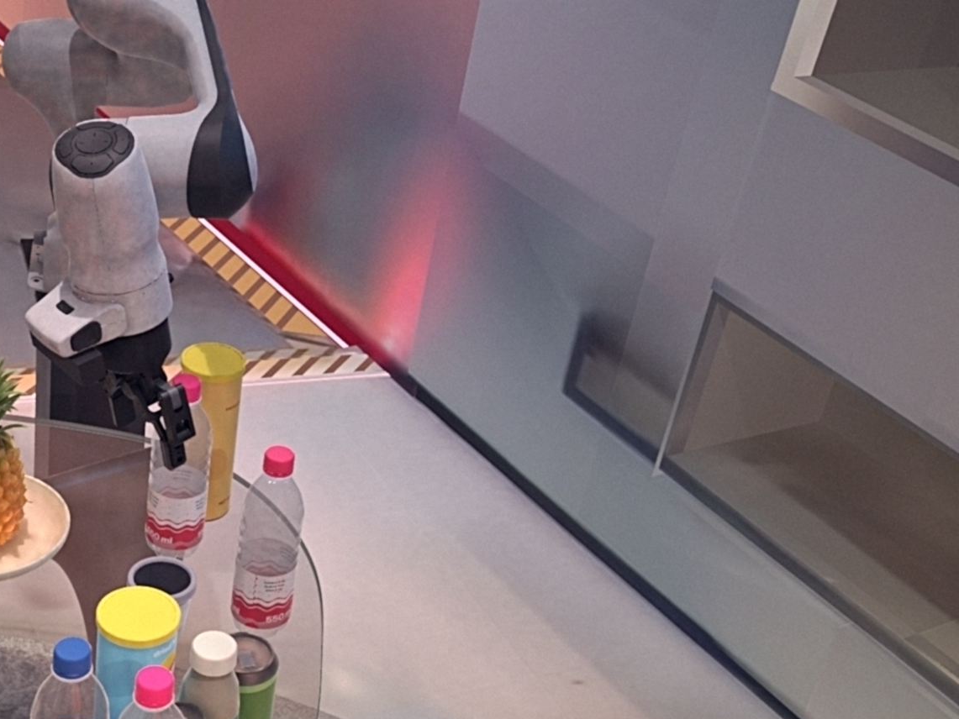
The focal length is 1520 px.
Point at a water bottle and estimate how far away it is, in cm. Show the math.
Pixel: (254, 606)
Endpoints: (237, 537), (299, 545)
Apparent size = √((299 − 237)² + (545 − 537)²) = 63 px
Physical size ≈ 6.2 cm
Distance = focal length × physical size / apparent size = 1520 × 6.2 / 63 = 149.6 cm
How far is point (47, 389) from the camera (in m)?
2.187
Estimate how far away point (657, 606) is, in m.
2.399
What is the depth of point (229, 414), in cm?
168.8
